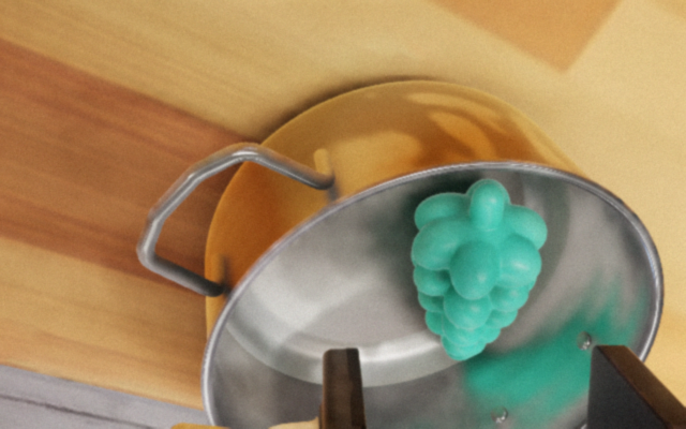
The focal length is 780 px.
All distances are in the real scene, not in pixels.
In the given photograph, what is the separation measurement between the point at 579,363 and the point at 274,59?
0.14 metres

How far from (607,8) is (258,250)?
12.9cm

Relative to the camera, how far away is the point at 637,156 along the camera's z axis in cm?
26.7

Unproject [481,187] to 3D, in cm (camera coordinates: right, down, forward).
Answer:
(3.9, -0.8, 22.2)

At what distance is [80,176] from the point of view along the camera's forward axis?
0.23 m

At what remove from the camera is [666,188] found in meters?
0.28

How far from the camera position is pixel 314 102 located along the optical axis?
230 mm

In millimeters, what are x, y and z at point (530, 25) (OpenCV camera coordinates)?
(55, -56, 230)

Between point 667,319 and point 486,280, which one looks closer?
point 486,280

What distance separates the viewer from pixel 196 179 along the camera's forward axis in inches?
6.60

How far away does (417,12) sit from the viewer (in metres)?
0.22

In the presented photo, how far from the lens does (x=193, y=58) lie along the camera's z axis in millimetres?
215

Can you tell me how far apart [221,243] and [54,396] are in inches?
3.82

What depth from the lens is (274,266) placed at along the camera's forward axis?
0.26 meters

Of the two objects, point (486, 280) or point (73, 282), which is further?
point (73, 282)

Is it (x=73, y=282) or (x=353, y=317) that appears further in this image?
(x=353, y=317)

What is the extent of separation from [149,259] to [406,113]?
0.07 metres
